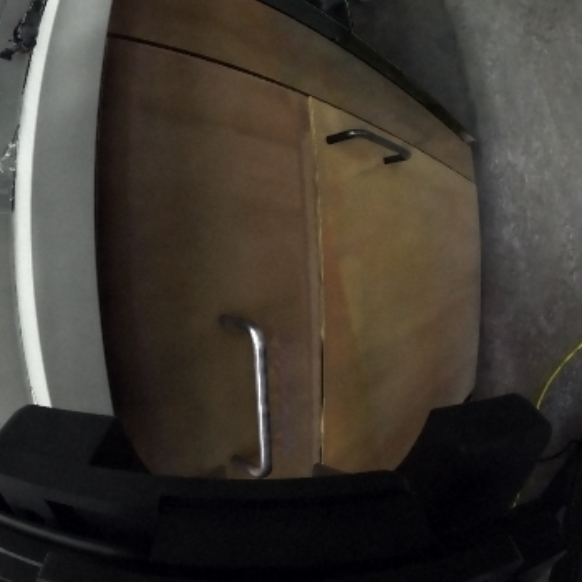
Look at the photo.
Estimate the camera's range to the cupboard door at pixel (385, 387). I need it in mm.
around 374mm

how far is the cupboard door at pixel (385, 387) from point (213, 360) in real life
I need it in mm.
around 235mm

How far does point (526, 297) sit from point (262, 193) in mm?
around 741mm

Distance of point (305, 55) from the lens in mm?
around 261mm

